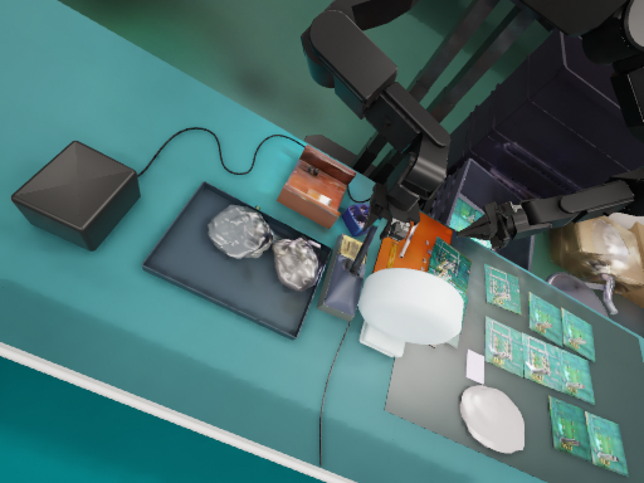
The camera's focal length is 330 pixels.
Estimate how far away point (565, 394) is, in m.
0.892
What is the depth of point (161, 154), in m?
0.747
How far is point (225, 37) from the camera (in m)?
2.060
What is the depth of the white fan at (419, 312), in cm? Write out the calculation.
Real size: about 19.0 cm
Edge pixels: (361, 312), (462, 312)
Apparent size = 462 - 361 = 101 px
Depth = focal length * real size / apparent size = 330 * 19.0 / 101 = 62.1 cm
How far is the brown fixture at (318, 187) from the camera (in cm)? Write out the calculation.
Real size: about 17.1 cm
Edge pixels: (303, 216), (334, 159)
Apparent size = sqrt((334 - 303)^2 + (216 - 159)^2) = 65 px
Depth = focal length * real size / apparent size = 330 * 17.1 / 65 = 86.8 cm
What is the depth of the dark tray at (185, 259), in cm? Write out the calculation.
Real size: about 34.0 cm
Edge pixels: (171, 224), (315, 292)
Apparent size = sqrt((315 - 171)^2 + (292 - 224)^2) = 159 px
Depth = focal length * real size / apparent size = 330 * 34.0 / 159 = 70.6 cm
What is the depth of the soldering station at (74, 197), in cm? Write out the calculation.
Real size: about 16.9 cm
Edge pixels: (46, 231), (109, 156)
Apparent size = sqrt((109 - 46)^2 + (231 - 156)^2) = 98 px
Depth = focal length * real size / apparent size = 330 * 16.9 / 98 = 56.9 cm
